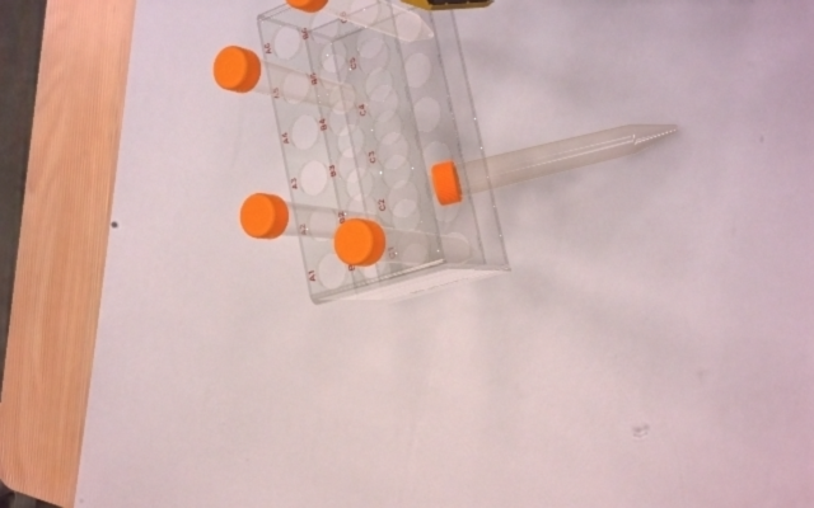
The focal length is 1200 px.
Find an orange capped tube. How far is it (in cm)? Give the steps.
Pixel: (275, 79)
Endpoints: (278, 96), (285, 66)
Size in pixels = √((285 − 278)² + (96 − 66)²) = 31 px
True size ≈ 1.5 cm
Depth = focal length × true size / size in pixels = 1200 × 1.5 / 31 = 58.1 cm
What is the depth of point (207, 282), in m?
0.720
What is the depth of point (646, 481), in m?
0.579
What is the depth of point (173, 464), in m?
0.730
